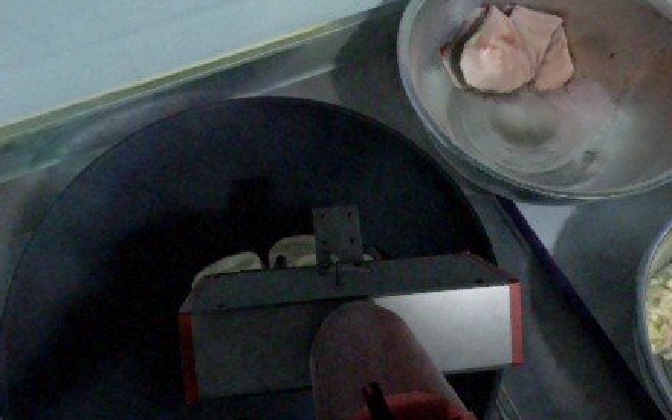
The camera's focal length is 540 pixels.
What's the depth of the meat chunk @ (x=480, y=66) in this frame, in centimetres?
=> 59.3cm.
Compare the depth of the surface at (x=388, y=190) and the raw pink meat @ (x=561, y=66). Which is farther?
=> The raw pink meat @ (x=561, y=66).
does the steel bowl @ (x=552, y=155) exceed 80cm in distance from the camera
Write 1 for yes and 0 for no.
=> 0
What's the distance from my viewpoint to the surface at (x=307, y=219), in centimetres?
=> 48.7cm.
I need the actual distance from the steel bowl @ (x=552, y=155) to the meat chunk @ (x=480, y=66), not the on-screen one. (Unit: centimetres)
=> 12.4cm.
